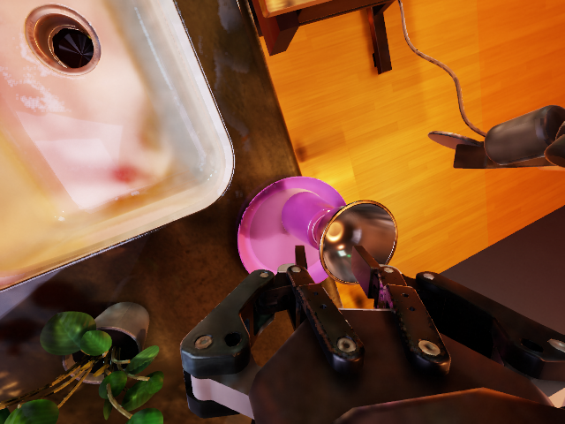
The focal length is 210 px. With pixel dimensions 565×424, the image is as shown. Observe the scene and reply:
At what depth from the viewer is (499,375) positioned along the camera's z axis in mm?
64

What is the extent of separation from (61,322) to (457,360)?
0.329 meters

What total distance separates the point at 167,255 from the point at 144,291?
65 millimetres

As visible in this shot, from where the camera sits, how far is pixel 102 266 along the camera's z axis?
0.957 feet

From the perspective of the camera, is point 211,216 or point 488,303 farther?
point 211,216

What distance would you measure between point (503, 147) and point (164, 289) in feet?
1.349

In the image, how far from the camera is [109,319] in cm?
26.3

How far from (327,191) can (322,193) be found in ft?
0.034

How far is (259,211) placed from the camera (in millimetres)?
333

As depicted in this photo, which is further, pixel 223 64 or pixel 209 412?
pixel 223 64

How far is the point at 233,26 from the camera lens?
272mm

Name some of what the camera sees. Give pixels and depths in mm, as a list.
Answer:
- sink drain (56, 47): 429 mm
- green leafy potted plant (124, 326): 260 mm

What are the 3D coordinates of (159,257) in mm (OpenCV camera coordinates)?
(-180, 67, 309)

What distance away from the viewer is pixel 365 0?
2.560 feet

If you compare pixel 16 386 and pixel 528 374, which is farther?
pixel 16 386

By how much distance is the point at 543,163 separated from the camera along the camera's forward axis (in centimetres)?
18.4

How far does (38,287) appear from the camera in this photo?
27.7cm

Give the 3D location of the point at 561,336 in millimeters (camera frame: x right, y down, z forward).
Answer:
(98, 44, 74)
